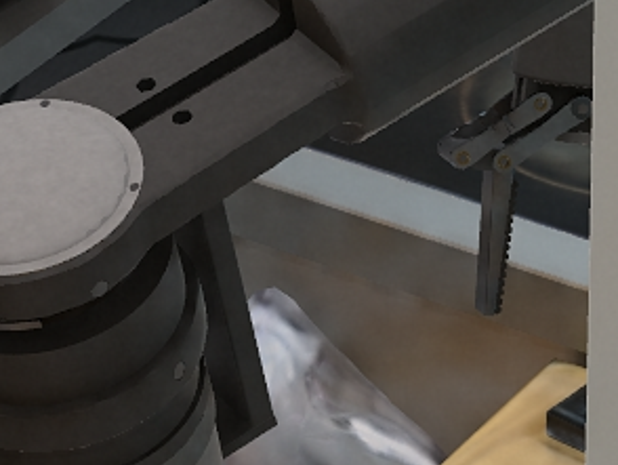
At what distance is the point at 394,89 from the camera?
1571 millimetres

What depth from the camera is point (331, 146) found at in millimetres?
2580

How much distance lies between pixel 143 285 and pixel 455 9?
150mm

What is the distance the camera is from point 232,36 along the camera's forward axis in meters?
1.58

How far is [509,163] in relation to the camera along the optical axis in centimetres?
199.6

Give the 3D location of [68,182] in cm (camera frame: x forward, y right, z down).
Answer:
(153.5, -8.4, -1.8)

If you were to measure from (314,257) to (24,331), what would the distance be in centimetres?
101.7

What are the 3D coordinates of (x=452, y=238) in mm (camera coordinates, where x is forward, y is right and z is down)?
(2492, 82, 4)

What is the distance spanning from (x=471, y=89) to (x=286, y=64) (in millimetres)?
1070

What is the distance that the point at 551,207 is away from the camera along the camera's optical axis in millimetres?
2518

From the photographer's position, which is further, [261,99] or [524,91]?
[524,91]

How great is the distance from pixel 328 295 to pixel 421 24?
3.312 feet

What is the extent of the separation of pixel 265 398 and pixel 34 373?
0.14 meters

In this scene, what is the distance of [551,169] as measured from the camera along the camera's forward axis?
2.55 metres

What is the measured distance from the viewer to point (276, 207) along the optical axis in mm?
2554

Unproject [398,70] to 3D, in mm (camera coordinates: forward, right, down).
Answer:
(1567, 32, -58)

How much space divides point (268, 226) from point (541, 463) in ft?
0.87

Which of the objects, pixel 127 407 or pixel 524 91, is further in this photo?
pixel 524 91

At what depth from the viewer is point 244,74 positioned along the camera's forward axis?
61.76 inches

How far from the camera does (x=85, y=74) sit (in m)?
1.58
